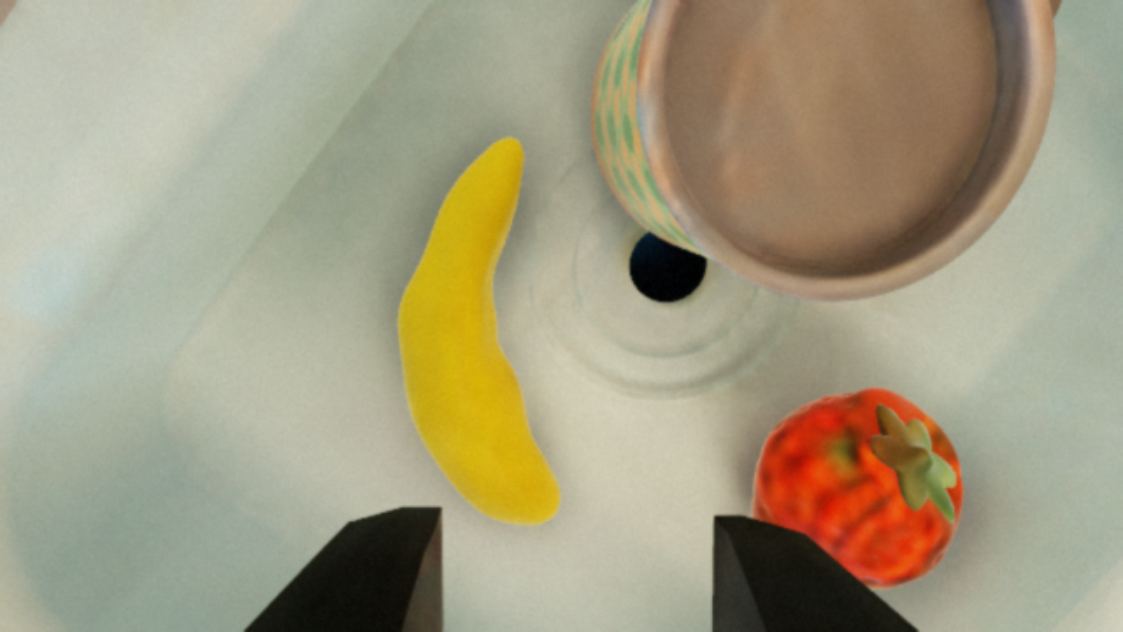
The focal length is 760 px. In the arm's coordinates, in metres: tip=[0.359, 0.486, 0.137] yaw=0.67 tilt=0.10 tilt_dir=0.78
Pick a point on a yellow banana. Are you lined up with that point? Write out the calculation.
Yellow banana: at (479, 413)
Going straight down, the gripper lands at: (545, 433)
Gap right in the picture ≈ -0.016 m
Gap up in the picture ≈ 0.014 m
Picture right, in the arm's axes = (cos(yaw), sin(yaw)) = (cos(0.67), sin(0.67)) = (0.784, 0.621)
Picture up, in the arm's axes = (-sin(yaw), cos(yaw)) = (-0.621, 0.784)
Move = gap right × picture right + gap up × picture up = -0.016 × (0.784, 0.621) + 0.014 × (-0.621, 0.784) = (-0.021, 0.001) m
New position = tip + move = (0.359, 0.486) + (-0.021, 0.001) = (0.338, 0.487) m
Distance to move = √((-0.021)² + 0.001²) = 0.021 m
Lined up (within 0.02 m)? 0.021 ≥ 0.02, so no
